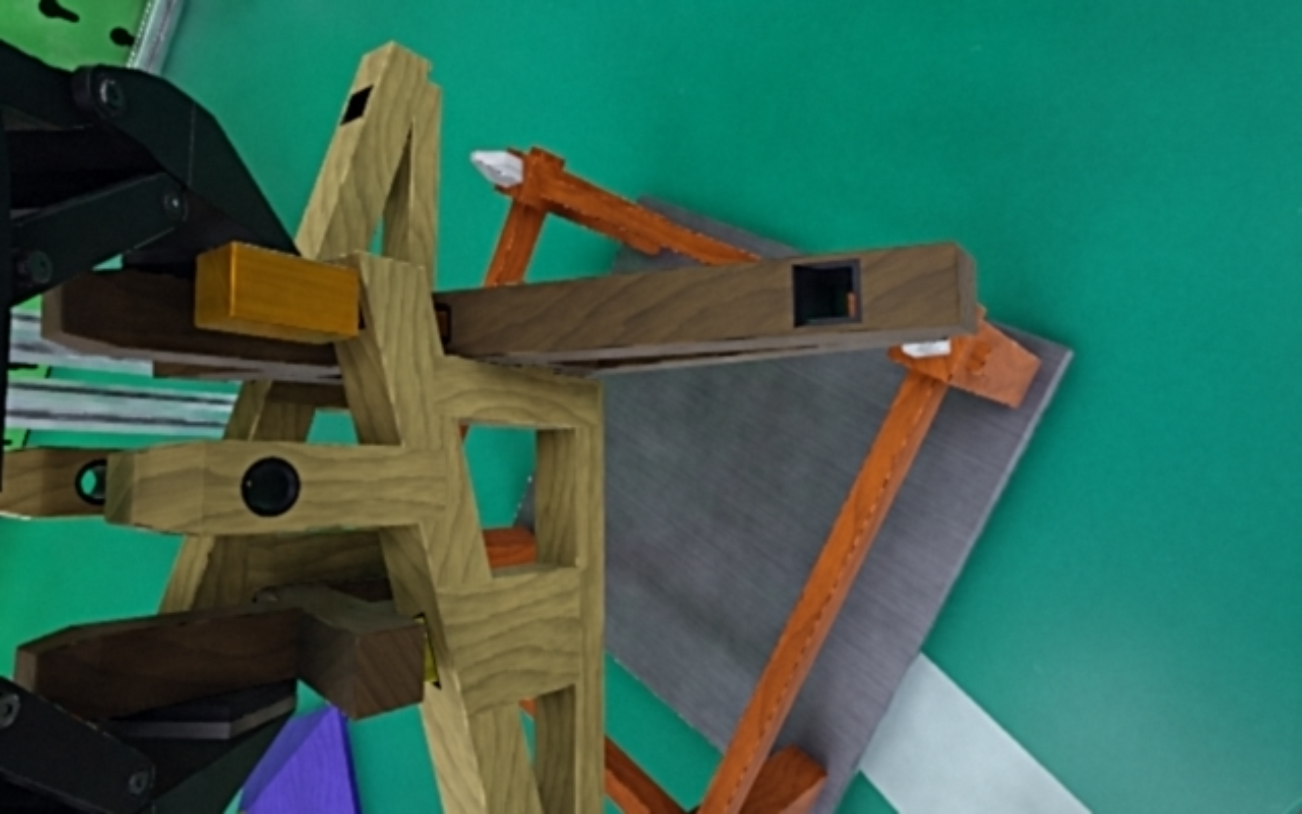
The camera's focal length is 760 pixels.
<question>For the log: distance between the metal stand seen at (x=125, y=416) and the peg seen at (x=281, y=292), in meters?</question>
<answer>0.388</answer>
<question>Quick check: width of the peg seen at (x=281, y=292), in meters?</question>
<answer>0.015</answer>
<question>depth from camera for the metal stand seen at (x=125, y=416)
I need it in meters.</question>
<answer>0.427</answer>
